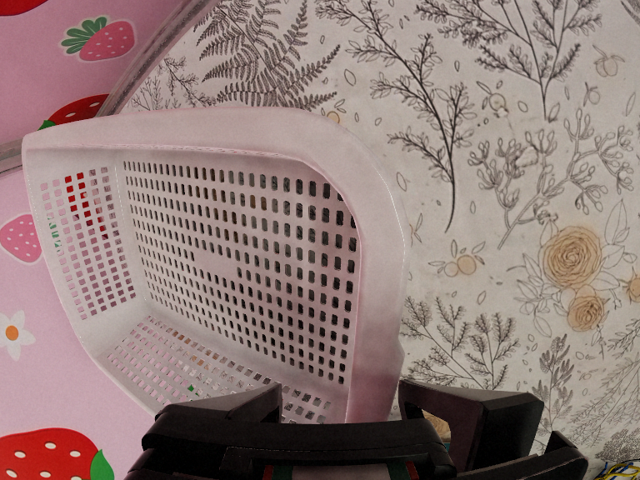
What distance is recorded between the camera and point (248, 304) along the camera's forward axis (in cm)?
26.9

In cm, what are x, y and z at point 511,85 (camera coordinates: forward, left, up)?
(13.2, -9.6, 7.8)

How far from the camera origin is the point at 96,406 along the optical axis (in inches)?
12.82

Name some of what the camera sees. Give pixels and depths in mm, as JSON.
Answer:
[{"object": "white plastic basket", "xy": [382, 221], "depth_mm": 78}]

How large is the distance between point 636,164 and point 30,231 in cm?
58.2

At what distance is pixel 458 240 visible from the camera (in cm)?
17.6

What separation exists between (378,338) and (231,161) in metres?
0.173

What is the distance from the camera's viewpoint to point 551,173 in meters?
0.138

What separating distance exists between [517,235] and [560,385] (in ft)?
0.409

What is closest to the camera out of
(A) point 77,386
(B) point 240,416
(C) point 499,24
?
(B) point 240,416

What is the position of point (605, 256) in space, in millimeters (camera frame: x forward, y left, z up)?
(135, -162, -9)

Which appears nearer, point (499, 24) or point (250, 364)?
point (499, 24)

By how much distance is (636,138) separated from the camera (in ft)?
0.348

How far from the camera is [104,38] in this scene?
22.8 cm

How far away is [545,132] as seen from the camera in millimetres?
132

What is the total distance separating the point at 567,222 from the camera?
5.57 inches

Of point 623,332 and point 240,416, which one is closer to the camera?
point 240,416

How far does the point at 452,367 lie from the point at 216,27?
298 millimetres
